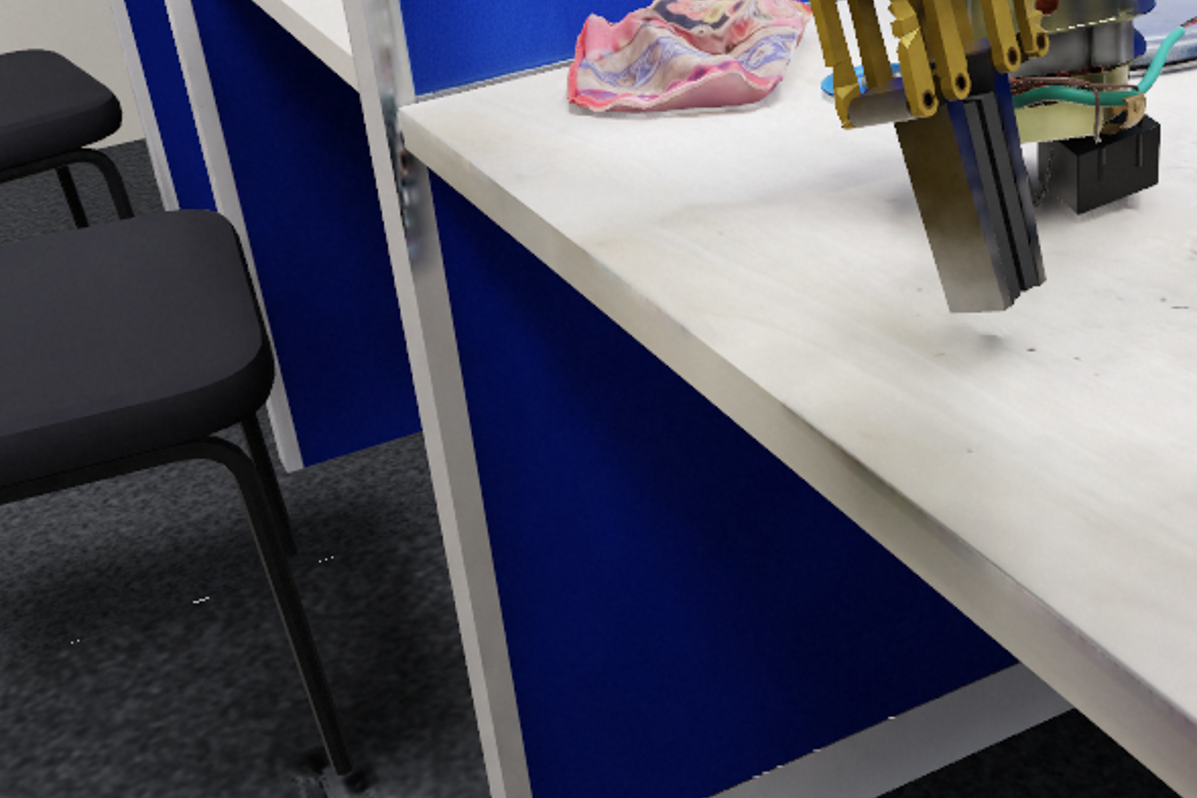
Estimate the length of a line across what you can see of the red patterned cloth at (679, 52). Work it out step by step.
Real size ≈ 12.4 cm
Edges: (573, 61), (798, 44)
Apparent size = sqrt((798 - 573)^2 + (61 - 44)^2) = 226 px
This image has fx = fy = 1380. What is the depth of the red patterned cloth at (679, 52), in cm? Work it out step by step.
Distance = focal length * real size / apparent size = 1380 * 12.4 / 226 = 75.7 cm
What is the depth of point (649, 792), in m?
1.142
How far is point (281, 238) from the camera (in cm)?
173.4
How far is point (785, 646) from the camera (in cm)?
113.5
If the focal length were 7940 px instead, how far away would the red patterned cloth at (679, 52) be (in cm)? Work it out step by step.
Distance = focal length * real size / apparent size = 7940 * 12.4 / 226 = 435.6 cm
